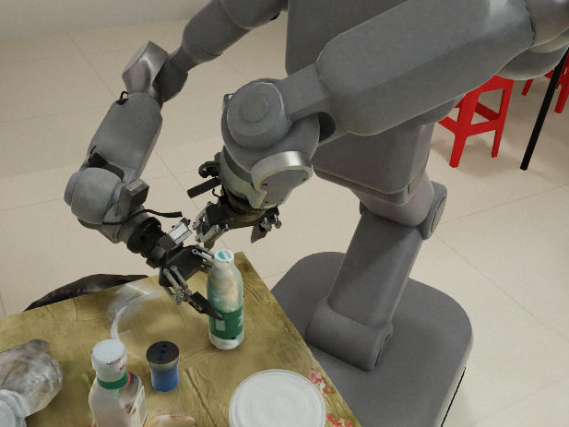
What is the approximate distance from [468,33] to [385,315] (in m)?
1.062

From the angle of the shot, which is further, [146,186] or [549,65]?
[146,186]

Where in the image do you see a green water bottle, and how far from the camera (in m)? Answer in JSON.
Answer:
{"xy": [230, 286], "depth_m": 0.884}

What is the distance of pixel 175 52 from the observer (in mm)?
1186

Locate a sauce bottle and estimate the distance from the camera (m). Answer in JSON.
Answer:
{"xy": [112, 417], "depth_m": 0.735}

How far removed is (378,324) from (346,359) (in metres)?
0.120

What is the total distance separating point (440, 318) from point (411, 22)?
1.241 metres

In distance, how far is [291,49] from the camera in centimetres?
96.2

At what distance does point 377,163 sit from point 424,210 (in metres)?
0.426

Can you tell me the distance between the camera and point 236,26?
1047mm

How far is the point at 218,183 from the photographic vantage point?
64.3 centimetres

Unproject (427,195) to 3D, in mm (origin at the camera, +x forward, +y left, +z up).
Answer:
(1347, -334, 41)

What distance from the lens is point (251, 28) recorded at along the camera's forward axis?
1040 millimetres

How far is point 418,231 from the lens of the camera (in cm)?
146.3

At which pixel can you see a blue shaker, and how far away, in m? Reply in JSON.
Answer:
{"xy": [162, 384], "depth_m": 0.875}

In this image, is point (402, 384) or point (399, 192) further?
point (402, 384)

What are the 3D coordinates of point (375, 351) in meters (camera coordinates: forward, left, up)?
(1.415, -0.224, -0.340)

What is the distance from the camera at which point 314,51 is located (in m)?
0.939

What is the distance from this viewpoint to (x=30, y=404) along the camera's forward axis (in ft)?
2.704

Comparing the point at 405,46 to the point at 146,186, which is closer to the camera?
the point at 405,46
